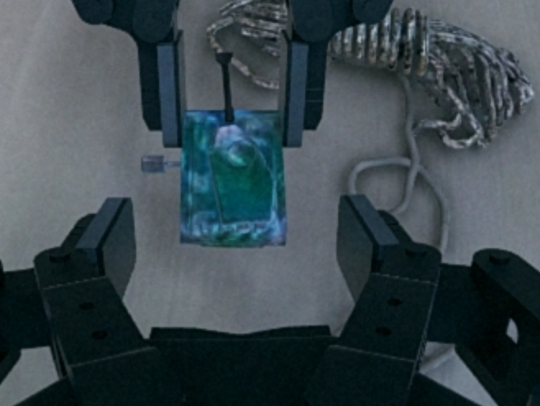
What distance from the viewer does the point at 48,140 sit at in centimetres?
29.2

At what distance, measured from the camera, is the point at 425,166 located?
0.303 meters

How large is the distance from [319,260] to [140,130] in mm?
126

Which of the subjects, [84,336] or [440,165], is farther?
[440,165]

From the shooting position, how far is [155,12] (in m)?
0.150

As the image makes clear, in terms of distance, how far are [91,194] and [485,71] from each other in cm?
24.6

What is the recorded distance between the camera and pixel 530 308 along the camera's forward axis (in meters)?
0.090

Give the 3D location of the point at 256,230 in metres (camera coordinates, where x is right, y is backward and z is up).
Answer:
(-0.004, -0.167, -0.009)

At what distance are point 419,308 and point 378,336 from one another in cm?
1.1

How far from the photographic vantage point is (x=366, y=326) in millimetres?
79

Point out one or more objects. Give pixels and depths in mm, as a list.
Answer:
- small green toy tank (243, 156): 164 mm

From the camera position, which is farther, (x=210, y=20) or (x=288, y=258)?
(x=210, y=20)

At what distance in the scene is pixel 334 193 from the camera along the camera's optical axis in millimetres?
294

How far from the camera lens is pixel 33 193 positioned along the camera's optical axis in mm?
281

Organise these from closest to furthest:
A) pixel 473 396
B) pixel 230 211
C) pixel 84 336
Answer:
pixel 84 336, pixel 230 211, pixel 473 396

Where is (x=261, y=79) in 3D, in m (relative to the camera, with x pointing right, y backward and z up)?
(-0.004, -0.307, 0.073)

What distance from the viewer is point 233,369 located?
7.8 cm

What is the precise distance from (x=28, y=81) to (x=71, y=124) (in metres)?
0.046
